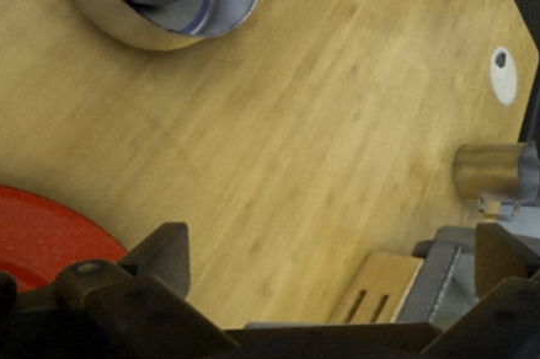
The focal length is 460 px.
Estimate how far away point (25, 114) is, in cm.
26.5
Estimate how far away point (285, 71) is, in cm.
40.6
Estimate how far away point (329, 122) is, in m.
0.44
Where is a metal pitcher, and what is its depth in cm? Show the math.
Pixel: (482, 175)
Edges: (453, 182), (539, 181)
Size in the image = √((539 - 453)² + (182 - 181)²) = 86 px
True size ≈ 10.7 cm
Distance from the camera = focal length · true size / size in the image = 460 · 10.7 / 86 = 57.2 cm
